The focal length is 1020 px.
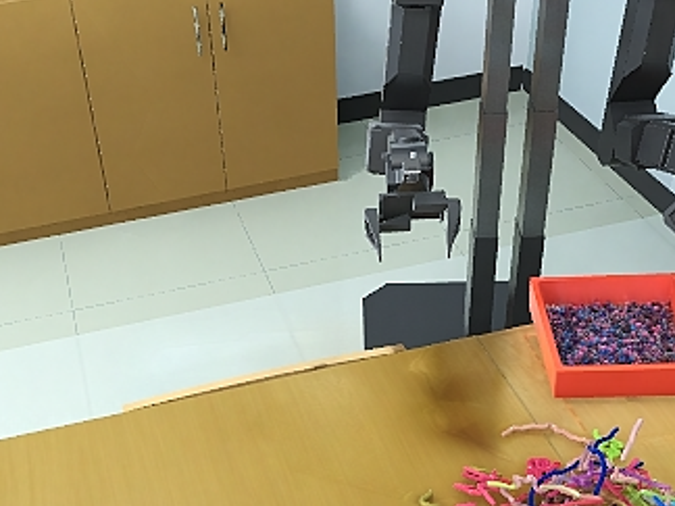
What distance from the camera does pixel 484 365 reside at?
1639 millimetres

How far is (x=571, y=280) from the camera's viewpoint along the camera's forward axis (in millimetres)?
1730

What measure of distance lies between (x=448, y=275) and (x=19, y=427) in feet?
4.38

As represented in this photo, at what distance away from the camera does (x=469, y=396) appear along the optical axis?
157.8cm

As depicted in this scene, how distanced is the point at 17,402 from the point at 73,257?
71.0cm

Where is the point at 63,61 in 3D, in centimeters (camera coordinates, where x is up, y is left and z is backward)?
(57.7, 82.5, -307.2)

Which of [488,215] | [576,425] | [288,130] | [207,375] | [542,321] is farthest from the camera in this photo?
[288,130]

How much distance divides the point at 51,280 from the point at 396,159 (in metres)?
1.82

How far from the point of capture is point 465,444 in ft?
4.89

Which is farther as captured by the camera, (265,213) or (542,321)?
(265,213)

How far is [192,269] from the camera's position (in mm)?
3190

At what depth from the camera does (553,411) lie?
154.7 centimetres

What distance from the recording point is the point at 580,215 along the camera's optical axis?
3.38m

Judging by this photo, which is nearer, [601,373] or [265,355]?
[601,373]

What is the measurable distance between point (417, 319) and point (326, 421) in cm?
102.1

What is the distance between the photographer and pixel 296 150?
348.5 centimetres

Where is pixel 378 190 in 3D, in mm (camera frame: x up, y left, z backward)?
(211, -135, -3554)

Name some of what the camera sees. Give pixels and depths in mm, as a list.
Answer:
- red tray (559, 375): 1545 mm
